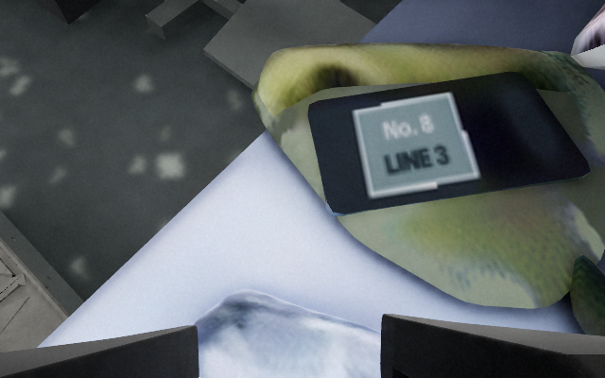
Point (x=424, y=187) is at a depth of 11 inches.
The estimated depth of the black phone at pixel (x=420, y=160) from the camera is 12 inches.
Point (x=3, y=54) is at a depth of 41 inches.
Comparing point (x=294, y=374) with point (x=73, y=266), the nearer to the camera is point (x=294, y=374).
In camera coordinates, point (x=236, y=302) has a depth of 10 inches.
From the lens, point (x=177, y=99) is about 38 inches away.
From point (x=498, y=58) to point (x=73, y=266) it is 29 inches.
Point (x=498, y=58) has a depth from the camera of 13 inches.
